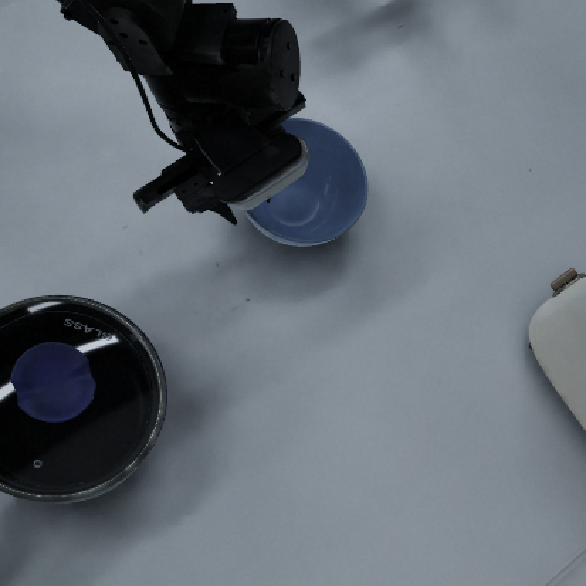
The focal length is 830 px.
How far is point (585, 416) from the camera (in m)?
0.858
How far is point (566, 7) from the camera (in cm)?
102.6
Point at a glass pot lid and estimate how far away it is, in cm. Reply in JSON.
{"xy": [53, 412], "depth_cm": 62.6}
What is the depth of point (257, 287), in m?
0.833
